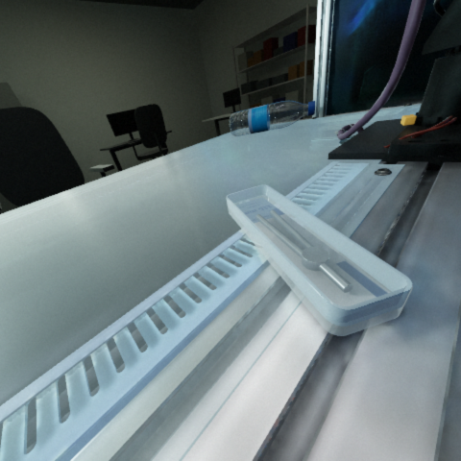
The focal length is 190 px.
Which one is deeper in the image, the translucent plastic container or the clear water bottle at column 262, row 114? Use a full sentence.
Comparing the clear water bottle at column 262, row 114 with the translucent plastic container, the object at greater depth is the clear water bottle.
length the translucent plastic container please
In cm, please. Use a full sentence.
The actual length of the translucent plastic container is close to 11.1 centimeters.
